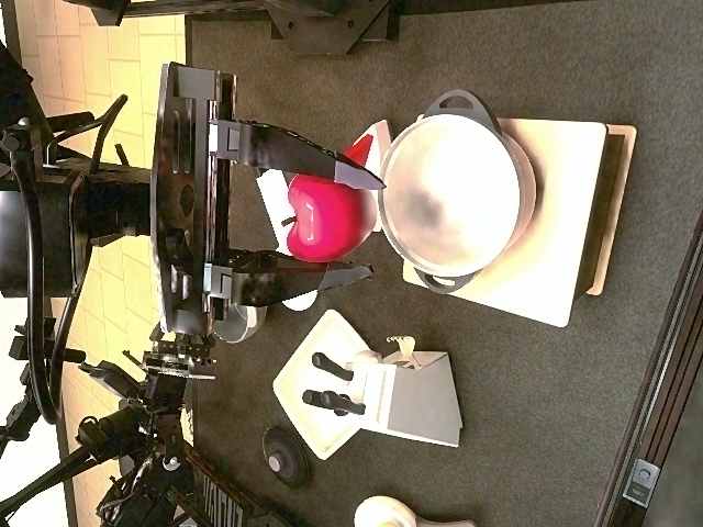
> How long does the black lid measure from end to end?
4.5 in
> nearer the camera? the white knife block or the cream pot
the cream pot
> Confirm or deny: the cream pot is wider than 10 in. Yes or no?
no
